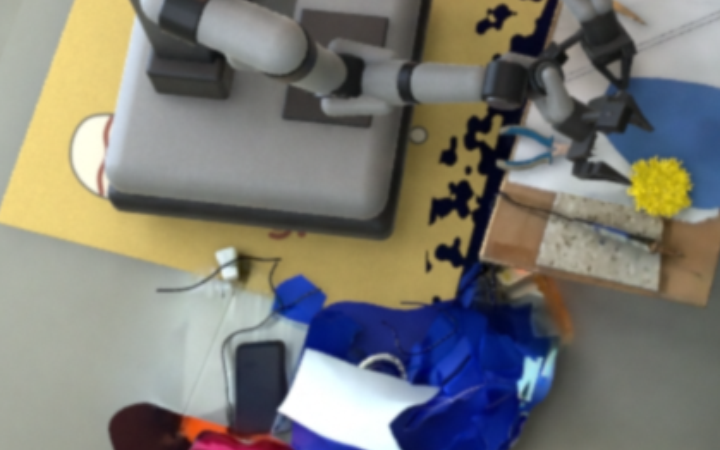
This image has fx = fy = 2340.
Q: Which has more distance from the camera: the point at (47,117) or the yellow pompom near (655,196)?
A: point at (47,117)
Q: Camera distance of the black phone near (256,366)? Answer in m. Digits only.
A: 3.9
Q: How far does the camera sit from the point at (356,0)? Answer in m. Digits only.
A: 3.9
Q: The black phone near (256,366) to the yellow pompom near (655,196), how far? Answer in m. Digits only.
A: 0.8
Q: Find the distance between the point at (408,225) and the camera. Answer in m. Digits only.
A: 3.9
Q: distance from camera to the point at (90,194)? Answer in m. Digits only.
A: 4.0
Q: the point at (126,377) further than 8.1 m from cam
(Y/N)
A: N
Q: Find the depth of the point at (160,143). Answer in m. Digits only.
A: 3.9
